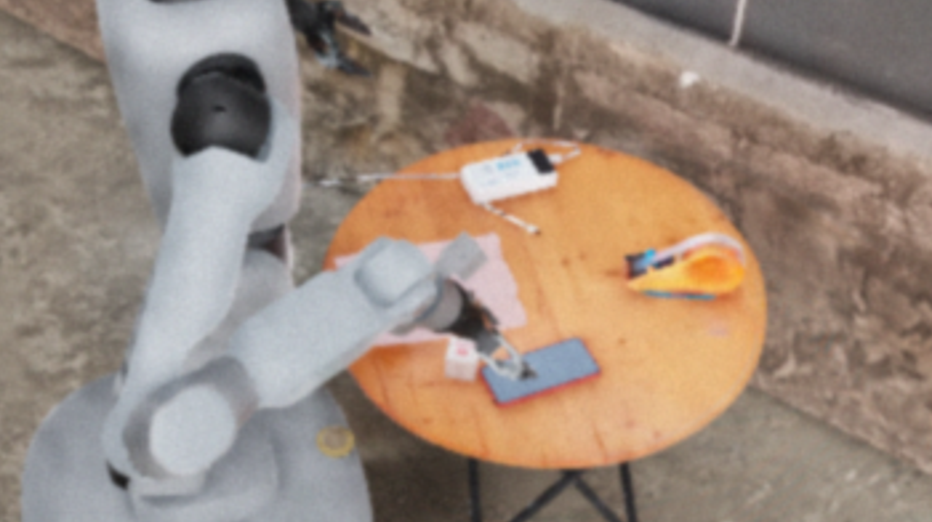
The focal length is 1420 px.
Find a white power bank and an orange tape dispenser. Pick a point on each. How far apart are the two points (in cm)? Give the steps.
White power bank: at (541, 166), depth ≈ 234.6 cm
Orange tape dispenser: at (685, 278), depth ≈ 213.7 cm
Gap across the image ≈ 25.3 cm
Depth gap = 234.6 − 213.7 = 20.9 cm
Distance = √(gap across the image² + depth gap²) = √(25.3² + 20.9²) = 32.8 cm
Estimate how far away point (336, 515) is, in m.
2.247
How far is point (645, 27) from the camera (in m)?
2.563
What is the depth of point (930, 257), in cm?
233.7
